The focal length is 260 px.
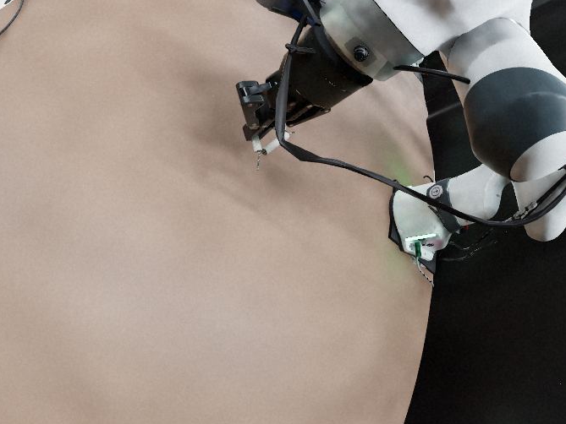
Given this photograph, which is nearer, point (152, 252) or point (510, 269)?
point (152, 252)

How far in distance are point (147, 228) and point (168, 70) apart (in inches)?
9.95

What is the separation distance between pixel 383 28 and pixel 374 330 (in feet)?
1.66

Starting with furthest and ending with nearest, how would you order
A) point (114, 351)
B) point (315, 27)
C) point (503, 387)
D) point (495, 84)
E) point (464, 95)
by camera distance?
point (503, 387) > point (114, 351) > point (315, 27) > point (464, 95) > point (495, 84)

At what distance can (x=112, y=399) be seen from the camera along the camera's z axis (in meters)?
0.20

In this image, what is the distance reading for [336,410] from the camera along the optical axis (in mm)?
373

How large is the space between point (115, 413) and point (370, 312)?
1.519 feet

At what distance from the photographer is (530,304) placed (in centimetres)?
38.7

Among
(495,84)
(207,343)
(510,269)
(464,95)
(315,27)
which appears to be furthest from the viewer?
(510,269)

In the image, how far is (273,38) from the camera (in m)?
0.51

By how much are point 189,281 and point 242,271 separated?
0.08m

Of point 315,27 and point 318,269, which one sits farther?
point 318,269

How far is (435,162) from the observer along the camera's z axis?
862 millimetres

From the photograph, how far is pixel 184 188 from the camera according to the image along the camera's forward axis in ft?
1.07

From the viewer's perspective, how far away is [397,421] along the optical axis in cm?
45.6

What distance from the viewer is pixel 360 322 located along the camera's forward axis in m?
0.45

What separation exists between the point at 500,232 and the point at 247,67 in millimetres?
744

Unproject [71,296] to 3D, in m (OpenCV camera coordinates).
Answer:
(-0.234, 0.096, 0.214)

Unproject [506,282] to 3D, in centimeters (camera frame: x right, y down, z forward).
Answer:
(55.7, 18.2, 47.1)

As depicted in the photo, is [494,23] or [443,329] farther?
[443,329]

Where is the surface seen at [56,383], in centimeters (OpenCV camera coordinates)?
(-25.4, 19.8, 17.0)

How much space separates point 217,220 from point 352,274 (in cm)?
27.0

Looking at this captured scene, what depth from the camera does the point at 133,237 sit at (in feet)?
0.90
